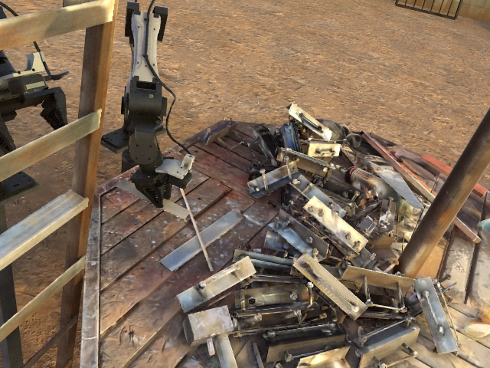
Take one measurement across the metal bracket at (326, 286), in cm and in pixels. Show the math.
True size ~ 17.3 cm
Opposite edges: (295, 259), (359, 315)
Size in the image = sqrt((359 - 295)**2 + (315 - 259)**2) = 85 px
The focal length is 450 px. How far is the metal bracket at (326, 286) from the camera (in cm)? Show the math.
Depth = focal length * true size / size in the image = 450 * 17.3 / 85 = 91.6 cm
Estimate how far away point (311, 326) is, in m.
0.910
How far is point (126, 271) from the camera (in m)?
0.966
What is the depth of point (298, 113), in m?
1.444
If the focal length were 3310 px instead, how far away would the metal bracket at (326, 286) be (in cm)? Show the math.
Depth = focal length * true size / size in the image = 3310 * 17.3 / 85 = 673.7 cm
